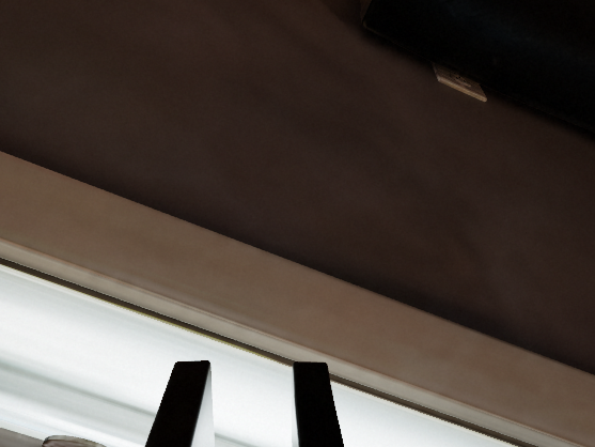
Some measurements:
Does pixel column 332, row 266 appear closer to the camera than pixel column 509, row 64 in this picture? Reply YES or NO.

YES.

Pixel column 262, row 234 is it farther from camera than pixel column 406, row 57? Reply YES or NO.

NO.

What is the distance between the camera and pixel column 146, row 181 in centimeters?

33.3

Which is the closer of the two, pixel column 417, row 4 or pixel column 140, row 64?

pixel column 140, row 64

